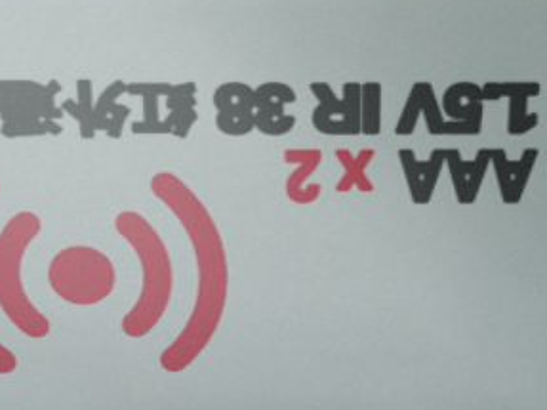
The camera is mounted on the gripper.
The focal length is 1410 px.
Q1. Give me the range from the camera to pixel (488, 245).
A1. Approximately 0.056 m.

Q2. Give me the range from the camera to pixel (456, 325).
A2. Approximately 0.057 m.

Q3. Give me the range from the camera to pixel (180, 105).
A3. Approximately 0.054 m.

